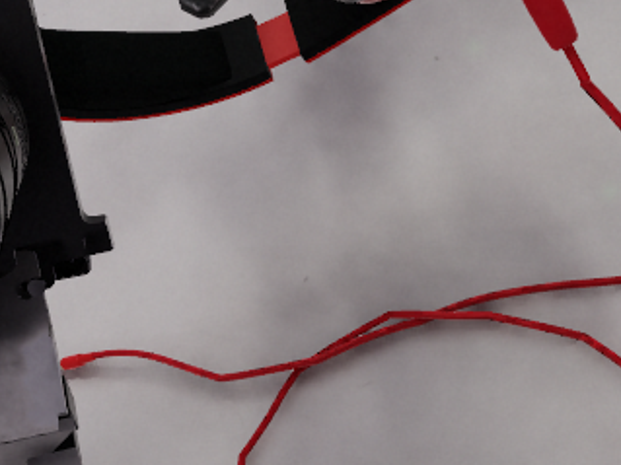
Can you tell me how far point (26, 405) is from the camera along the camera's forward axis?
0.474 m

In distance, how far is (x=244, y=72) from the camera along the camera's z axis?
608 mm

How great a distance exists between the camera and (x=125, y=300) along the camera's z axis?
72.5cm

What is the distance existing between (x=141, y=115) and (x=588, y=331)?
0.175 metres

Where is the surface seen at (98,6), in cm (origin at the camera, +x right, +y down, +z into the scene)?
(-12.1, -12.9, 96.1)

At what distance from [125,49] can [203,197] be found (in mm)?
160

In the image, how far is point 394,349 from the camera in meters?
0.614

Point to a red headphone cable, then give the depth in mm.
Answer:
(563, 28), 419 mm

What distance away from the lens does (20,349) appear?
47.6 cm

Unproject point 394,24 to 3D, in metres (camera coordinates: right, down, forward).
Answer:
(0.038, -0.096, 0.782)

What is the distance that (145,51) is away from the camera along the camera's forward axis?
0.606 metres

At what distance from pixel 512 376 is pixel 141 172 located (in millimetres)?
281

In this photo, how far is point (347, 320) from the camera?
0.640 meters

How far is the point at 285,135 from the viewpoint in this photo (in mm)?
759
